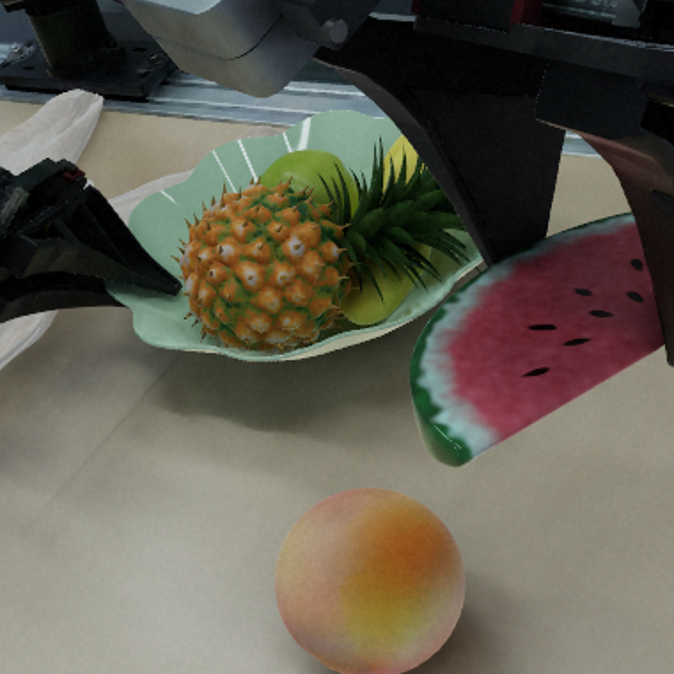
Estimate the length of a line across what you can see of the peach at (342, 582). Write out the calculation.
True size: about 7.4 cm
Edge pixels: (275, 582), (464, 582)
Apparent size = 464 - 275 = 189 px
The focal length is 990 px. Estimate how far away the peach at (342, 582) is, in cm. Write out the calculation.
Distance from the camera = focal length * true size / apparent size = 990 * 7.4 / 189 = 38.8 cm
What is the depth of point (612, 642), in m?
0.399
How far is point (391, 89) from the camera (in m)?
0.265
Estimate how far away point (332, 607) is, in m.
0.372
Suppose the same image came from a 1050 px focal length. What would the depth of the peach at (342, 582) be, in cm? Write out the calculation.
Distance from the camera = focal length * true size / apparent size = 1050 * 7.4 / 189 = 41.1 cm
